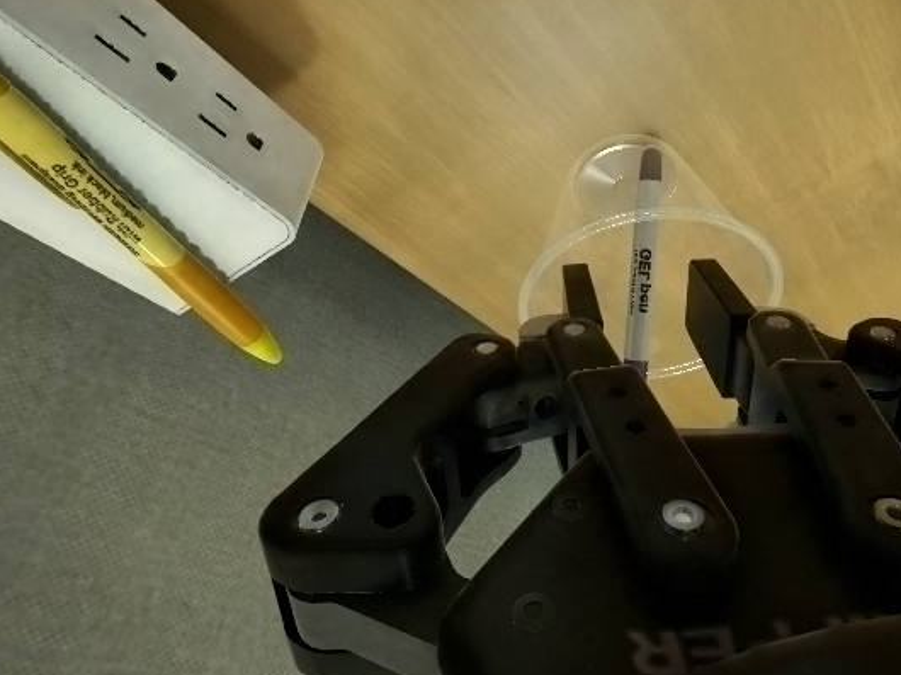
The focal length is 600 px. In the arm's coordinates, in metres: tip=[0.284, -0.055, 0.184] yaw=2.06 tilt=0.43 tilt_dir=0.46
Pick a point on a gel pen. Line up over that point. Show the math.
Gel pen: pixel (636, 301)
Going straight down, the gripper lands at: (600, 86)
Gap right in the picture ≈ 0.014 m
Gap up in the picture ≈ -0.067 m
Picture right, in the arm's axes = (cos(yaw), sin(yaw)) = (cos(2.06), sin(2.06)) = (-0.470, 0.883)
Picture up, in the arm's axes = (-sin(yaw), cos(yaw)) = (-0.883, -0.470)
Move = gap right * picture right + gap up * picture up = 0.014 * (-0.470, 0.883) + (-0.067) * (-0.883, -0.470) = (0.053, 0.044) m
New position = tip + move = (0.284, -0.055) + (0.053, 0.044) = (0.337, -0.011) m
Distance to move = sqrt(0.053^2 + 0.044^2) = 0.069 m
Already lined up (within 0.02 m)? 0.069 >= 0.02, so no
